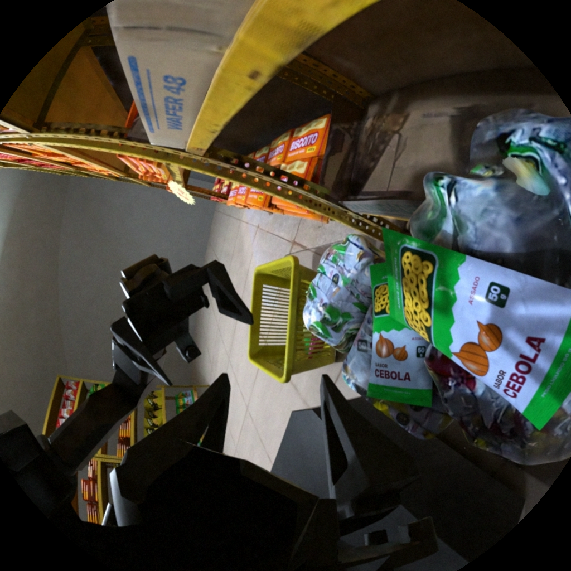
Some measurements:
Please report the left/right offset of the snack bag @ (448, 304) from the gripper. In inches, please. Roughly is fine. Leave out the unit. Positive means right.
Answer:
+5
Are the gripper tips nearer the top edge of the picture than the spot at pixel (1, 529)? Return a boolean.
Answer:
True
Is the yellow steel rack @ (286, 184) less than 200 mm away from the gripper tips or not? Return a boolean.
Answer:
False
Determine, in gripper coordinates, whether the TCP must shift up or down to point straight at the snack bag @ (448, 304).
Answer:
up
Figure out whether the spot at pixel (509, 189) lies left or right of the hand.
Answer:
right
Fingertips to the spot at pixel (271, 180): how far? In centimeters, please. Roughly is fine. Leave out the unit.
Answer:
35
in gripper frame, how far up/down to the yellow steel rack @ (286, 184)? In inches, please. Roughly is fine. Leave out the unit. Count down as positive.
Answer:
-4
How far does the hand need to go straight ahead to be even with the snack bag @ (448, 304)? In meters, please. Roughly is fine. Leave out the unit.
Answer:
0.04
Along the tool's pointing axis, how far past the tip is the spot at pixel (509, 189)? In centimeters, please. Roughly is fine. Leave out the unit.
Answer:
5
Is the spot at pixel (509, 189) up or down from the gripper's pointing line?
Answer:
up
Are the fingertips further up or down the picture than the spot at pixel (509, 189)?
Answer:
Down
